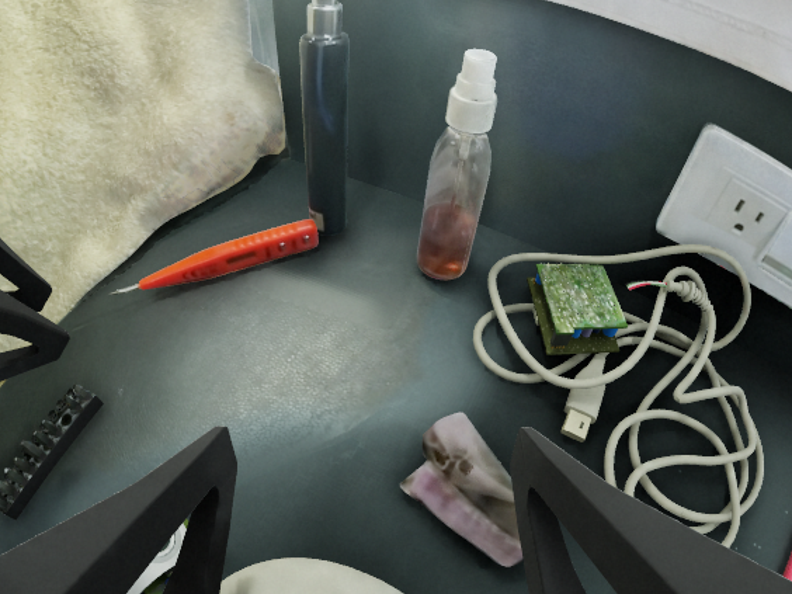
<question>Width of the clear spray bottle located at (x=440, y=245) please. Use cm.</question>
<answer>3.0 cm</answer>
